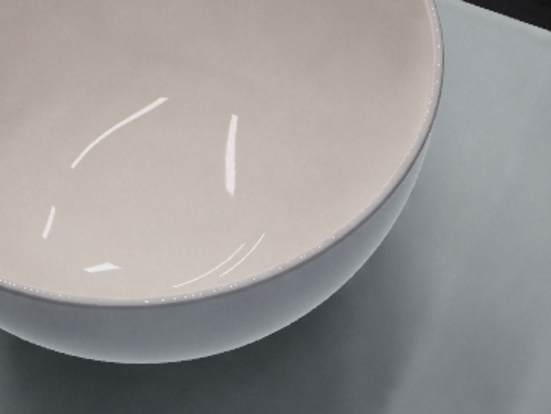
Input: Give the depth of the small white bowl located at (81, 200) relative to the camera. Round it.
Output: 33cm
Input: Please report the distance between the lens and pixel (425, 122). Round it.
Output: 27cm
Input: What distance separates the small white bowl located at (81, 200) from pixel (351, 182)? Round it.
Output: 6cm
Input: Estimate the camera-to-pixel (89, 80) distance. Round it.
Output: 34cm
